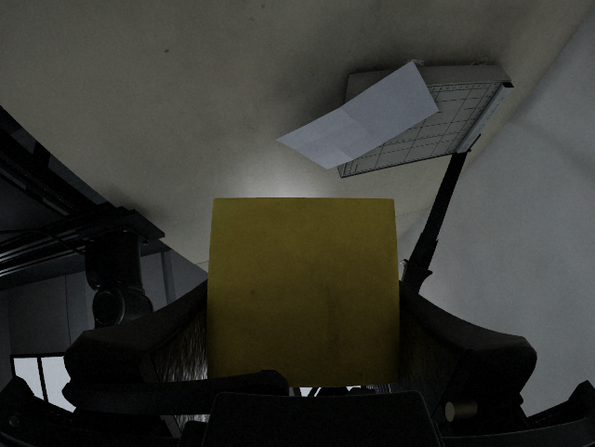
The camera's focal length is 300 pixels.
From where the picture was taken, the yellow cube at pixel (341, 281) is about 89 millimetres away.
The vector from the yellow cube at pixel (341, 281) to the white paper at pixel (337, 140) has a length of 281 millimetres.
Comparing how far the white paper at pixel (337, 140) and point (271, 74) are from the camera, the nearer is point (271, 74).
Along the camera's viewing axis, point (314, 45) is 245 millimetres out.
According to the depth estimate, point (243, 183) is 456 millimetres from the camera.
